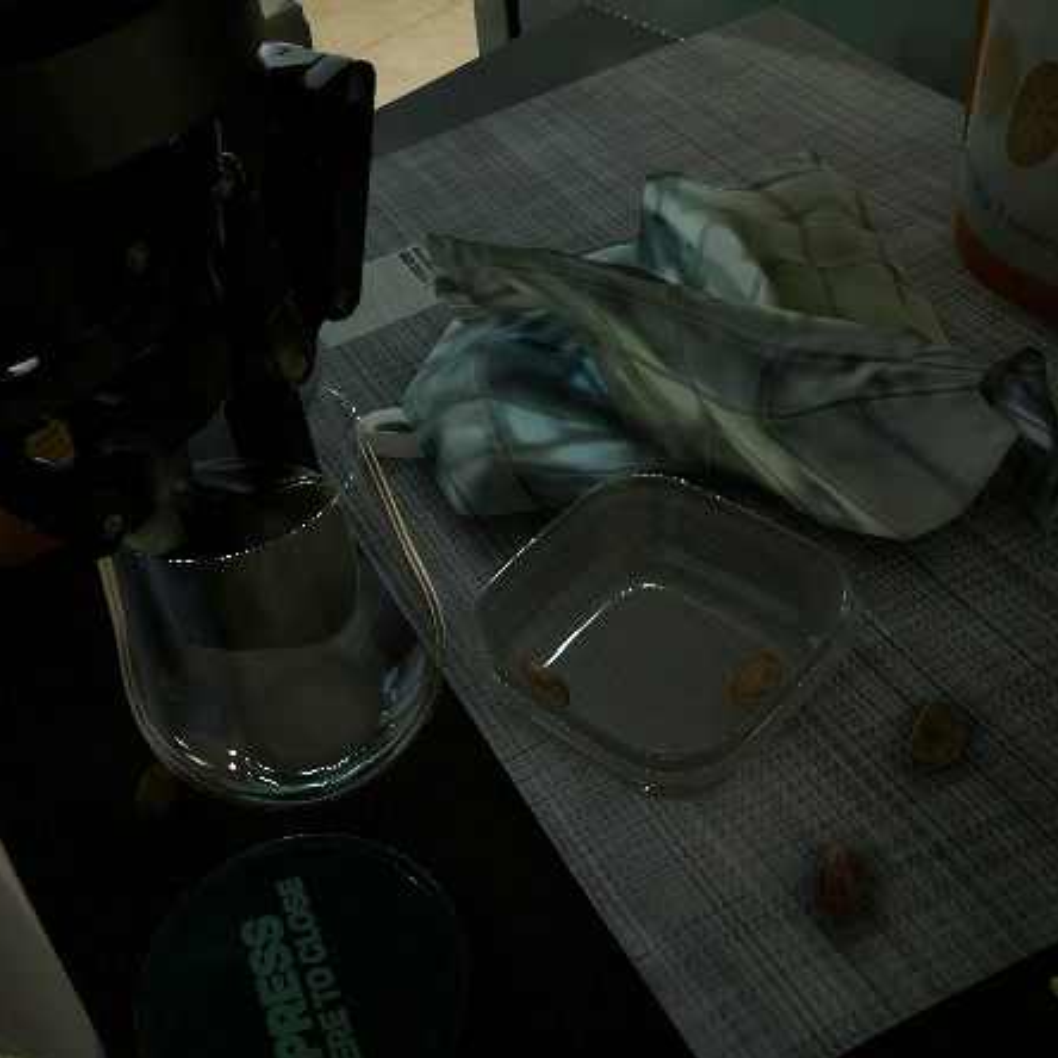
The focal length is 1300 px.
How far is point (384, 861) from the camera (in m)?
0.350
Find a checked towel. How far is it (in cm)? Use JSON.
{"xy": [718, 279], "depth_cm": 44.1}
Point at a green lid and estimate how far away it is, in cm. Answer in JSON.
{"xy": [232, 990], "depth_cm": 33.4}
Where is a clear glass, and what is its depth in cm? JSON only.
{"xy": [315, 623], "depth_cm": 30.8}
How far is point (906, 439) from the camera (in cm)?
36.7
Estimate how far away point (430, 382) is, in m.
0.480
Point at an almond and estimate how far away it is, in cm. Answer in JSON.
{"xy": [832, 873], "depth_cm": 32.2}
